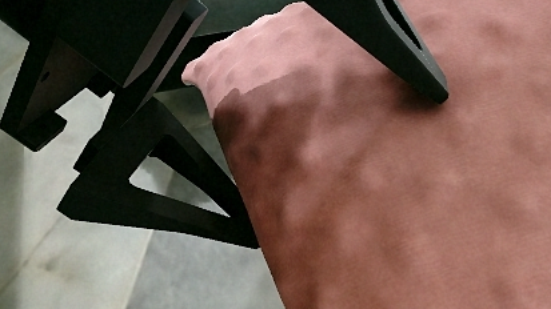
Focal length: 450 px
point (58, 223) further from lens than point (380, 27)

Yes

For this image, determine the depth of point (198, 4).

Roughly 169 mm

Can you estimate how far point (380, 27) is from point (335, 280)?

Roughly 67 mm

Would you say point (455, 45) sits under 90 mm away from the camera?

No

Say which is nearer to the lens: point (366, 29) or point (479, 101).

Point (366, 29)

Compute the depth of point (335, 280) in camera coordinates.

Roughly 123 mm

